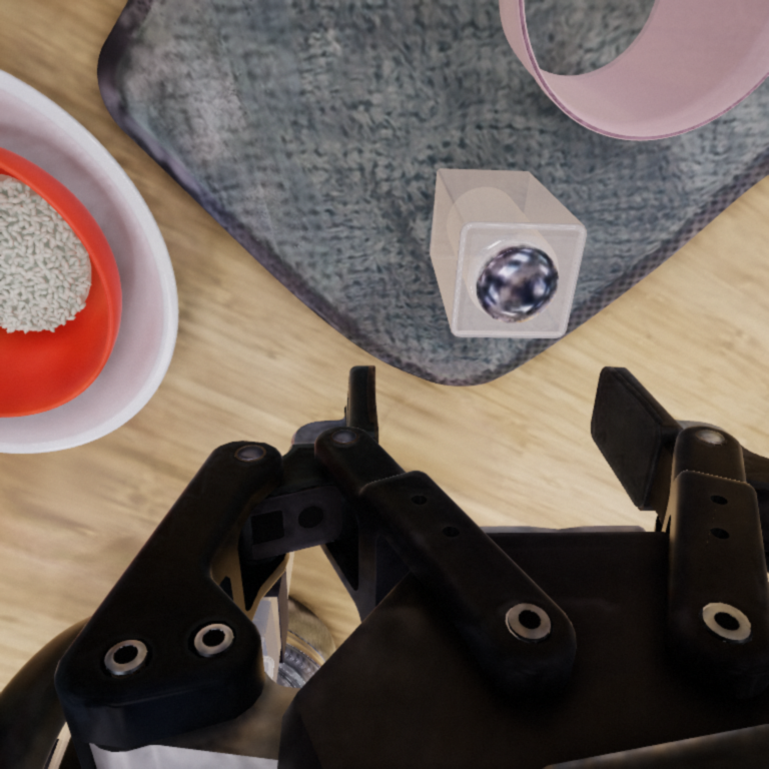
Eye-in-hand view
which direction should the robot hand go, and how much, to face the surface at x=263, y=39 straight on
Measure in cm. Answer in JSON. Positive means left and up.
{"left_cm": 7.0, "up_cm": 9.5}
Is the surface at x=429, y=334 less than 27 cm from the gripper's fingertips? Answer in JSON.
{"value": true}
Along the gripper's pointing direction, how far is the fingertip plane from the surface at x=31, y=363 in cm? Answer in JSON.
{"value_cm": 8.9}
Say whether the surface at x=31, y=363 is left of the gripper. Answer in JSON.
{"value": true}
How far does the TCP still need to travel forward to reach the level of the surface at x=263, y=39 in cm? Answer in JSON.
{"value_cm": 9.8}
